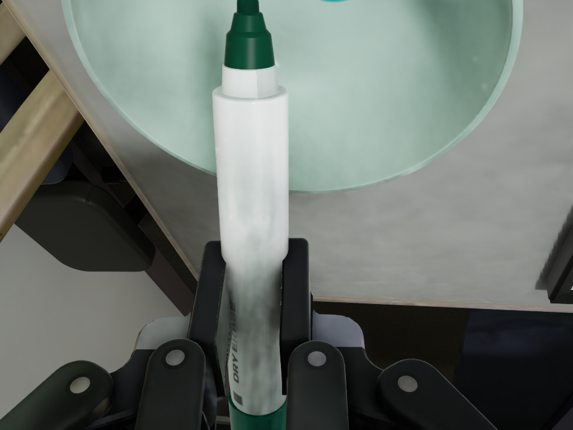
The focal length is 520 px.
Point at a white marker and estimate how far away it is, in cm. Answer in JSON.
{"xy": [245, 169], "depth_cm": 12.1}
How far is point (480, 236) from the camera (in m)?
0.38
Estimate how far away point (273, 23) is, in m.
0.24
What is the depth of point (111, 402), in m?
0.11
